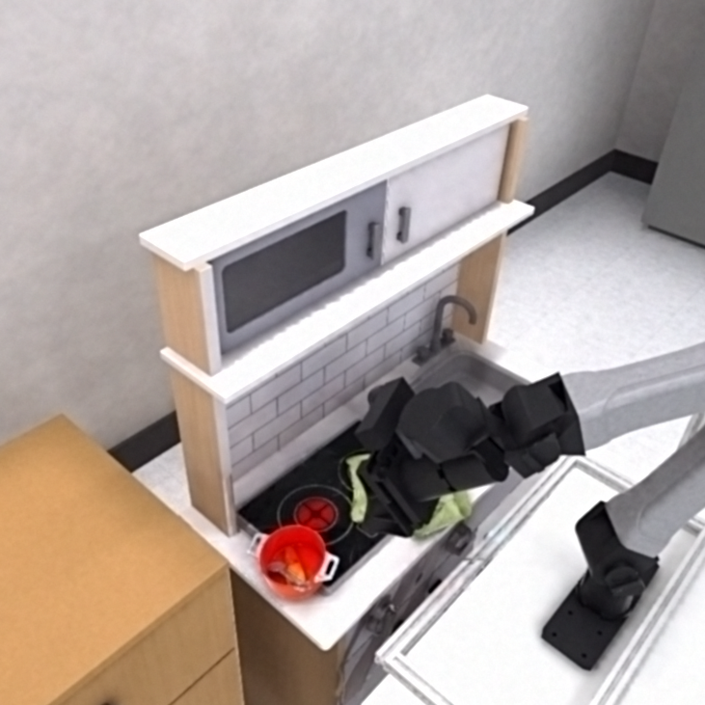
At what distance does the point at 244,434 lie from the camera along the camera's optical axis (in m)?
1.026

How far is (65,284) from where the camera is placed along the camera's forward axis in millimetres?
1390

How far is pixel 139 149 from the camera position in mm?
1382

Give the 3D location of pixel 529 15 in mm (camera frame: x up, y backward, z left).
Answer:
(1030, -2216, -543)

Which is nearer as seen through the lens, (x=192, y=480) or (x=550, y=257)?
(x=192, y=480)

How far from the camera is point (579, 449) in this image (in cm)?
69.9

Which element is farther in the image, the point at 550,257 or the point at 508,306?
the point at 550,257

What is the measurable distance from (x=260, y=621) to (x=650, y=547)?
55.1 cm

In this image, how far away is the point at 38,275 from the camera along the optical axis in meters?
1.337

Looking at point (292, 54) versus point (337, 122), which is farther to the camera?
point (337, 122)

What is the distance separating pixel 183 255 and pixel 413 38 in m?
1.368

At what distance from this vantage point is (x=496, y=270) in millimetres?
1249

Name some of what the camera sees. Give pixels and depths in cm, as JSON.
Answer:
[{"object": "tap spout", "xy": [456, 299], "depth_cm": 123.2}, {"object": "stove knob", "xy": [386, 622], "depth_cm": 94.6}]

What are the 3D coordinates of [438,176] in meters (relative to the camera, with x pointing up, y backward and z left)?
(0.248, -1.015, -0.120)

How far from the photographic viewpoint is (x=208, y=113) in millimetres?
1467

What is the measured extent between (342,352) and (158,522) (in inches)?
16.40

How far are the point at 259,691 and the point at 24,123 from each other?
1.013m

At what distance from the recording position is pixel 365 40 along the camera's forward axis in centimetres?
171.7
